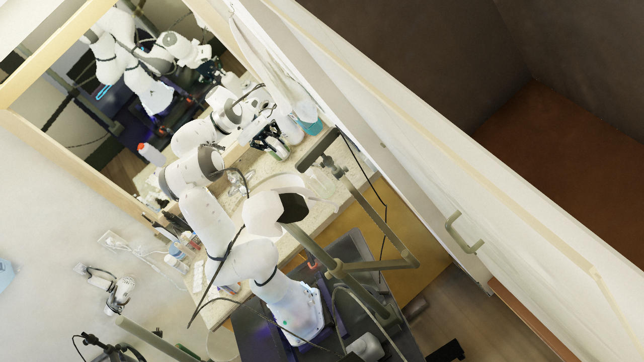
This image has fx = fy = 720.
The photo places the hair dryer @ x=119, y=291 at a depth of 3.09 metres.
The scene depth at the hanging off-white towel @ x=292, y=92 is 2.52 metres.
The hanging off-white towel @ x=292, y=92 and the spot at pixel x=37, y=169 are 1.01 metres apart.
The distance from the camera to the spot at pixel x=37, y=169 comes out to 2.70 metres.
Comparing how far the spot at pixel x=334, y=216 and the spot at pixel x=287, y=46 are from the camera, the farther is the spot at pixel x=334, y=216.
